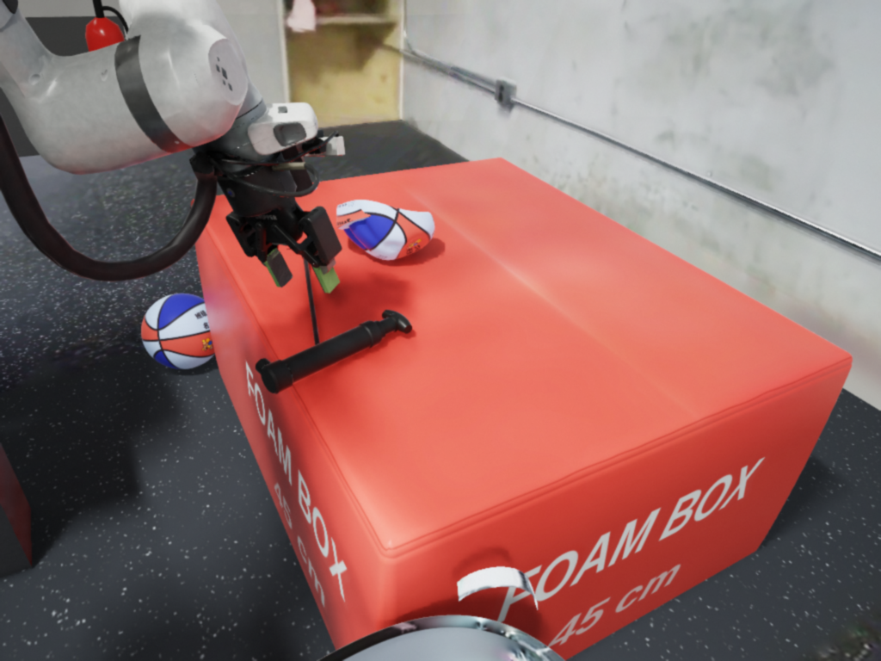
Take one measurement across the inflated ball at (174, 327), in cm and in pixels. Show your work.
Real size ≈ 16.9 cm
Endpoints: (168, 295), (183, 369)
Size in the image = √((183 - 168)² + (369 - 295)²) = 76 px
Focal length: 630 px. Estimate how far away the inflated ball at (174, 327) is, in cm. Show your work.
Distance from the camera = focal length · real size / size in the image = 630 · 16.9 / 76 = 140.1 cm
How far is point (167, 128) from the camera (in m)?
0.524
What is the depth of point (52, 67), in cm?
51.5
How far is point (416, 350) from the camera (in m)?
0.848
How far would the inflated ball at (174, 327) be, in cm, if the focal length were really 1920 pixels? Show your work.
Distance from the camera = focal length · real size / size in the image = 1920 · 16.9 / 76 = 426.9 cm
